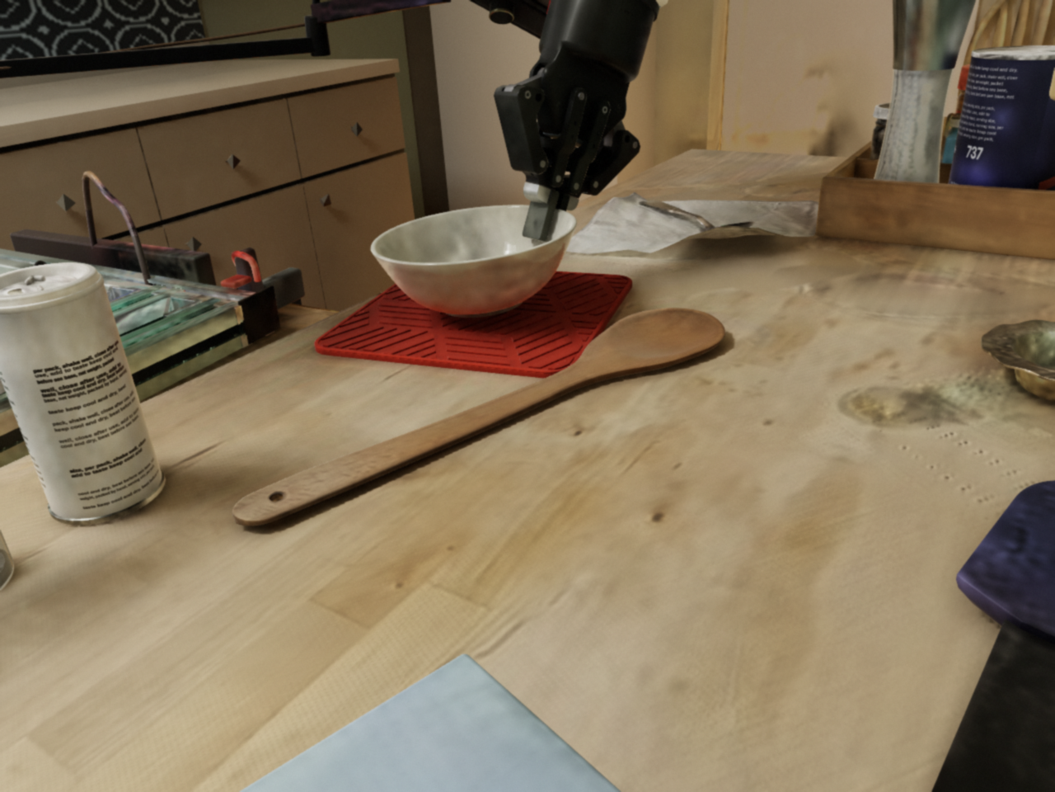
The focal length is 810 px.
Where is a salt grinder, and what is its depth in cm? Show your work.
Position in the image: (924, 106)
Edge pixels: (887, 120), (942, 127)
Size in the image = sqrt((942 - 887)^2 + (127 - 120)^2) = 55 px
True size: about 4.4 cm
Depth = focal length * true size / size in the image = 810 * 4.4 / 55 = 64.8 cm
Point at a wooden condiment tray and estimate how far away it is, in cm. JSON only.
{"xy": [1011, 209], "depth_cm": 63.3}
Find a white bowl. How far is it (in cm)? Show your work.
Position in the image: (495, 275)
Edge pixels: (387, 273), (566, 251)
Size in the image = sqrt((566 - 387)^2 + (273 - 251)^2) = 180 px
True size: about 11.9 cm
Depth = focal length * true size / size in the image = 810 * 11.9 / 180 = 53.5 cm
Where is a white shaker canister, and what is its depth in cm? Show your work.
Position in the image: (113, 468)
Edge pixels: (32, 266), (111, 519)
Size in the image = sqrt((111 - 32)^2 + (519 - 266)^2) = 265 px
True size: about 12.1 cm
Depth = focal length * true size / size in the image = 810 * 12.1 / 265 = 37.0 cm
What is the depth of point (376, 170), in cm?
237.1
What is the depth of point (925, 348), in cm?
50.1
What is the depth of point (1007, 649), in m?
0.27
